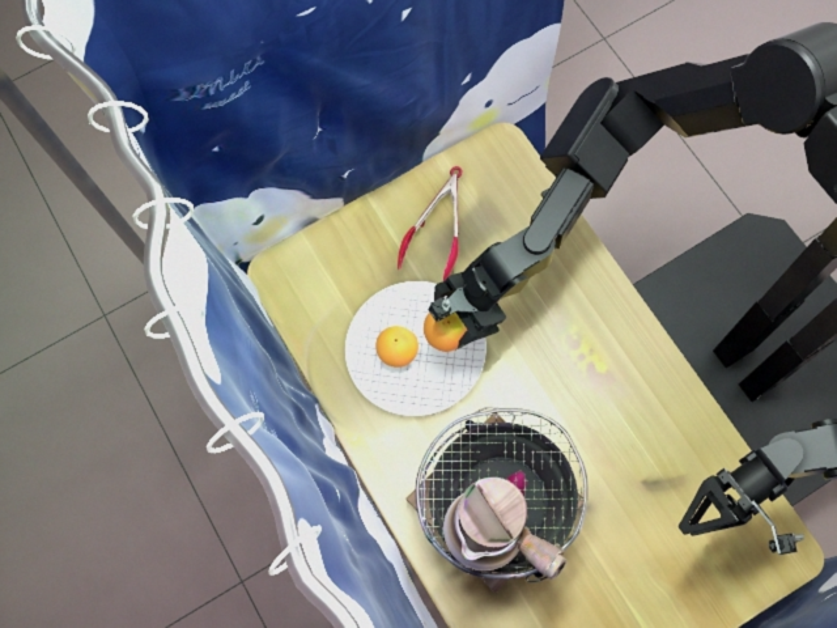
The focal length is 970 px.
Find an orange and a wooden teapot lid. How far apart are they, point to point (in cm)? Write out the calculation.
Orange: pixel (396, 355), depth ≈ 170.0 cm
Wooden teapot lid: pixel (498, 505), depth ≈ 138.5 cm
Gap across the image ≈ 25.2 cm
Depth gap = 170.0 - 138.5 = 31.5 cm
Straight-line distance = sqrt(gap across the image^2 + depth gap^2) = sqrt(25.2^2 + 31.5^2) = 40.3 cm
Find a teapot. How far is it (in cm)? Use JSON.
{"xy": [496, 556], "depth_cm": 139.2}
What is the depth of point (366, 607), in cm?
91.1
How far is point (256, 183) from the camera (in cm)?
162.6
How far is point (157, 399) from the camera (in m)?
2.520
